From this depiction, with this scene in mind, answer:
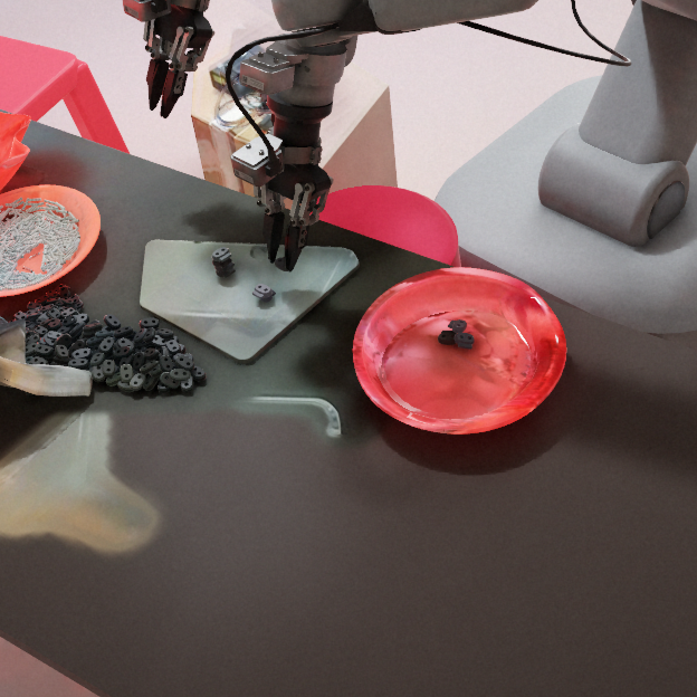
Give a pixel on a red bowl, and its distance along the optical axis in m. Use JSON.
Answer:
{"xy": [514, 312], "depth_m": 1.378}

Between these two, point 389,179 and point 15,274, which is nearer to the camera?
point 15,274

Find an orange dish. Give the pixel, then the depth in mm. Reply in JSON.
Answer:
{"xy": [86, 217], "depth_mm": 1569}

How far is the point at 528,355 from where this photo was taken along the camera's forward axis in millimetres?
1342

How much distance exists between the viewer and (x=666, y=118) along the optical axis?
6.334 ft

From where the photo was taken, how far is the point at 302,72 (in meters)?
1.297

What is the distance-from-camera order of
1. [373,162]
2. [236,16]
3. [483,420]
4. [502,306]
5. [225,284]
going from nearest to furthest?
[483,420] < [502,306] < [225,284] < [373,162] < [236,16]

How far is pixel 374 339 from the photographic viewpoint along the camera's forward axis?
53.90 inches

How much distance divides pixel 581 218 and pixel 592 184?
0.064m

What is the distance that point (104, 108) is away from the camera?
91.72 inches

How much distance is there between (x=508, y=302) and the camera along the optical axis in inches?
54.43

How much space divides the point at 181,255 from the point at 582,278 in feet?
2.290

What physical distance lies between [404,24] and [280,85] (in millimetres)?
138

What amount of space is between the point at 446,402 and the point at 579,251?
2.463ft

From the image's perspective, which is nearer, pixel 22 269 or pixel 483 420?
pixel 483 420

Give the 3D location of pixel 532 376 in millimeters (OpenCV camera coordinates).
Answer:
(189, 29, 1319)

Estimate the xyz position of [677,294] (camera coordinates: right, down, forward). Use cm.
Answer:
(48.8, -8.0, 190.3)

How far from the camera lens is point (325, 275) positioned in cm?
147.0

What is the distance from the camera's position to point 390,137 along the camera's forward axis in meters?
2.166
